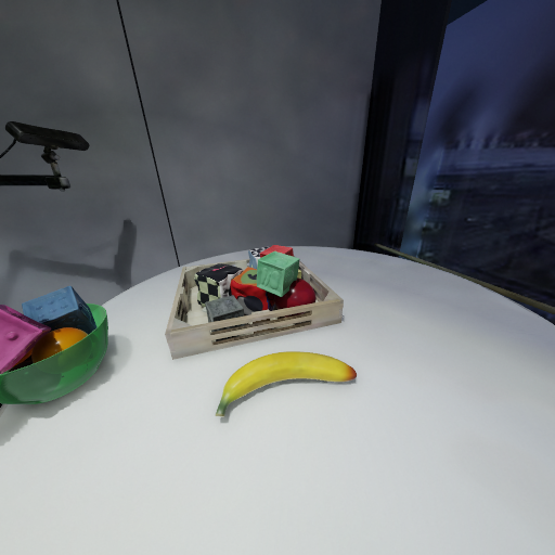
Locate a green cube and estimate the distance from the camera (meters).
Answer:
(279, 271), 0.360 meters

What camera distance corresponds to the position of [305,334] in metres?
0.396

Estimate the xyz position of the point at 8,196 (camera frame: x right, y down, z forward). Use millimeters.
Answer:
(-972, -291, 799)

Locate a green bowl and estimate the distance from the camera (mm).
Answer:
[82,360], 282 mm

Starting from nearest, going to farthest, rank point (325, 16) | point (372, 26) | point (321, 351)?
point (321, 351), point (325, 16), point (372, 26)

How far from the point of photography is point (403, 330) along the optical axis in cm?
39.8

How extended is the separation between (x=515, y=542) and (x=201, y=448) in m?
0.271

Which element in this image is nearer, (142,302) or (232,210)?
(142,302)

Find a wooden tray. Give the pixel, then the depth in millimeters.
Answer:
(193, 339), 345 millimeters

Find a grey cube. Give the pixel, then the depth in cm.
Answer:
(232, 307), 38.3 cm

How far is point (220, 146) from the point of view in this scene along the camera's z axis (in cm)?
93.5

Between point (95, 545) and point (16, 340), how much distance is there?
0.202 metres

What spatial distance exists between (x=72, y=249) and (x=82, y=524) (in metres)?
1.057

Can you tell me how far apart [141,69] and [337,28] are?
0.783m

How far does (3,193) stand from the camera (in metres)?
0.792

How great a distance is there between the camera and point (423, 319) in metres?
0.425

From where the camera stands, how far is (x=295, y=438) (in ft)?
0.789

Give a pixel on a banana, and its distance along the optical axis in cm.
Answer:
(261, 375), 28.1 cm

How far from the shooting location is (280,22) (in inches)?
32.96

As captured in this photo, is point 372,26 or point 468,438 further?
point 372,26

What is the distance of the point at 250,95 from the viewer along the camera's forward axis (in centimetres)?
89.9

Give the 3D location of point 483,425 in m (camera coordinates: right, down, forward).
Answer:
(0.229, 0.164, 0.246)
